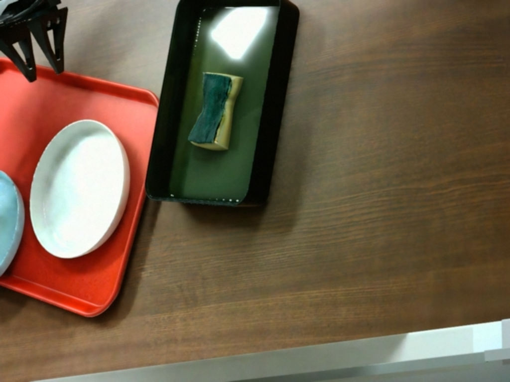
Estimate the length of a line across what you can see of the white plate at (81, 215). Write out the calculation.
True size ≈ 18.4 cm
Opposite edges: (60, 257), (99, 122)
Apparent size = √((99 − 60)² + (257 − 122)²) = 141 px
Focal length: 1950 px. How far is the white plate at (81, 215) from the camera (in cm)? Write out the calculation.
Depth = focal length × true size ÷ apparent size = 1950 × 18.4 ÷ 141 = 254.5 cm
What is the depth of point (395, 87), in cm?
222.1
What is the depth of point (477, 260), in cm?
208.9
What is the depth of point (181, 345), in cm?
238.3
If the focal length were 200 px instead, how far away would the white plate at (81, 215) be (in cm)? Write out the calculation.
Depth = focal length × true size ÷ apparent size = 200 × 18.4 ÷ 141 = 26.1 cm
